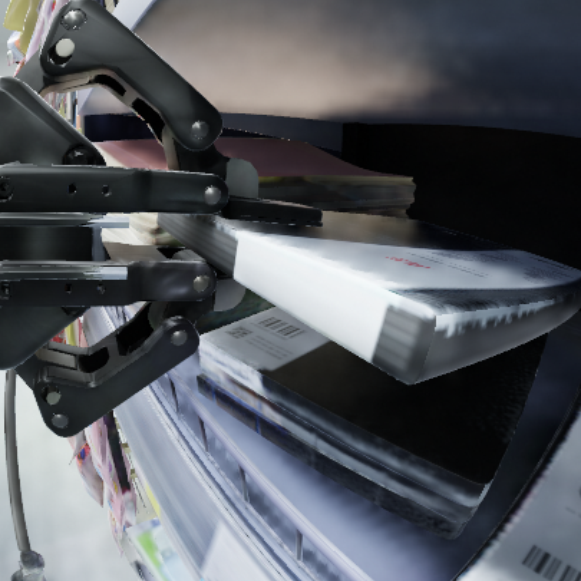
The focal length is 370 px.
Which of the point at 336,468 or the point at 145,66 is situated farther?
the point at 336,468

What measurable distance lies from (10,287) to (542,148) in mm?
413

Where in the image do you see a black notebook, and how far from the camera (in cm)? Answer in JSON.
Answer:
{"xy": [442, 317], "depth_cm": 4.9}

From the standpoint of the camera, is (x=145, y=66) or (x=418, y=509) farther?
(x=418, y=509)

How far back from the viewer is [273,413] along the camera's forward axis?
0.489ft

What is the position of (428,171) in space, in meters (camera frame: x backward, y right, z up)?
(-0.410, 0.166, 0.143)

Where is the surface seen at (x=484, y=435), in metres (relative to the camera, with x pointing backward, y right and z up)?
(-0.107, 0.066, -0.049)

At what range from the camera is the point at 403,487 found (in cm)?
10.9

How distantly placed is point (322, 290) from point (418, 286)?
1.7 centimetres

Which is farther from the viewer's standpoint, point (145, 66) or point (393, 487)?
point (393, 487)

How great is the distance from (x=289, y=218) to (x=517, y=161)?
32.6 cm

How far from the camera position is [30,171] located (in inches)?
2.74

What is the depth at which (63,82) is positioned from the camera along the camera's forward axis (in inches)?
2.99

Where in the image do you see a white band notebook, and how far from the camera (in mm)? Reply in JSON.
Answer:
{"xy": [211, 370], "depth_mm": 176}

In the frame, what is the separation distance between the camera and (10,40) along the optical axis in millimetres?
321

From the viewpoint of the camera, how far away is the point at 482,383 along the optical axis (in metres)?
0.14

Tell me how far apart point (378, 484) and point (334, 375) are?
0.154 ft

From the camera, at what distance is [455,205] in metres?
0.39

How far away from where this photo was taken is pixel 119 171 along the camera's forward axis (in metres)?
0.08
